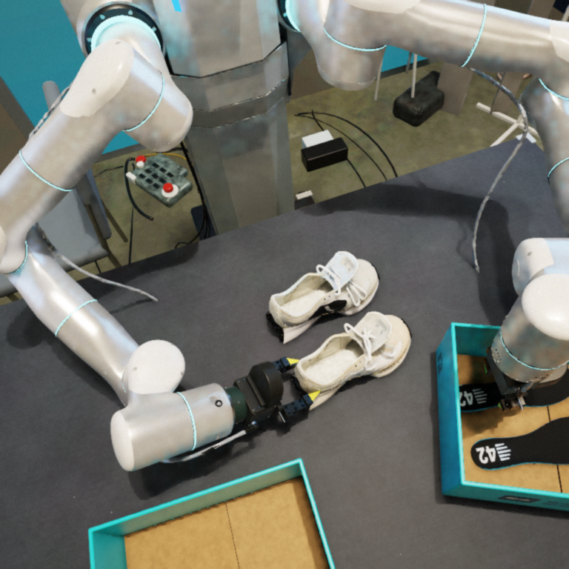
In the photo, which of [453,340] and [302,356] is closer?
[453,340]

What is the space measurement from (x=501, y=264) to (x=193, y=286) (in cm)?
76.8

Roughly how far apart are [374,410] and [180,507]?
424 mm

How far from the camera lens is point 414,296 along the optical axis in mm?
1082

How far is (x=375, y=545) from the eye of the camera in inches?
32.49

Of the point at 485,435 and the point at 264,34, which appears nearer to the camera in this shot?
the point at 485,435

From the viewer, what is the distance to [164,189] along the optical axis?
2.36 metres

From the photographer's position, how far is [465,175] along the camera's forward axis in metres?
1.27

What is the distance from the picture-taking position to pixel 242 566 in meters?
0.82

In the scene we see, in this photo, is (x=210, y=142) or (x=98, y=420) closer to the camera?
(x=98, y=420)

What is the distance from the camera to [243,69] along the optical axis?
102.0 cm

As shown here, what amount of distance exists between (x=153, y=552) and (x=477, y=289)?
0.89 metres

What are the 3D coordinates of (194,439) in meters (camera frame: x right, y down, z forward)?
(-0.150, 0.258, 0.750)

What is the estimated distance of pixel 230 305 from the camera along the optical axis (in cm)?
110.7

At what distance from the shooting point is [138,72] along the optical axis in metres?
0.72

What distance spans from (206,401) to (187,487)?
0.808 ft

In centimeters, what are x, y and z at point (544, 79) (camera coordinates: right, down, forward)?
(46.7, -36.9, 81.2)
